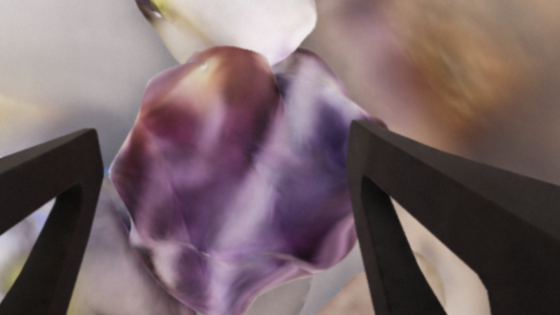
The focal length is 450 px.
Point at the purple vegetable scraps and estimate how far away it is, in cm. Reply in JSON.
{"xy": [220, 156], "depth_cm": 12.2}
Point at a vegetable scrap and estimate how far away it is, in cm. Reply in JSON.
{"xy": [272, 7], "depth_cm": 12.2}
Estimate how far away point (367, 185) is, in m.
0.098
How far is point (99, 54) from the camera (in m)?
0.147
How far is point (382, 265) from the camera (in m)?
0.088
